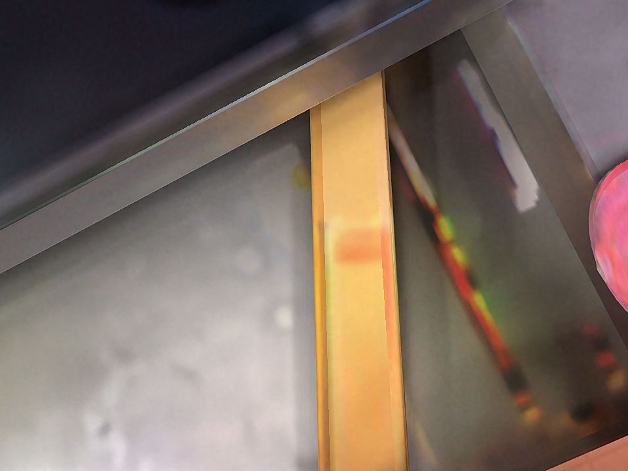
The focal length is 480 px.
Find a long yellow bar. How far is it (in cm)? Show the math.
Position in the image: (350, 384)
Edge pixels: (314, 275), (396, 270)
Apparent size = sqrt((396 - 314)**2 + (275 - 270)**2) = 82 px
Physical size ~ 2.9 cm
Depth = focal length * physical size / apparent size = 480 * 2.9 / 82 = 17.0 cm
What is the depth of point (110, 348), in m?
0.196
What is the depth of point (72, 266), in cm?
20.0
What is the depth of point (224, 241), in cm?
19.5
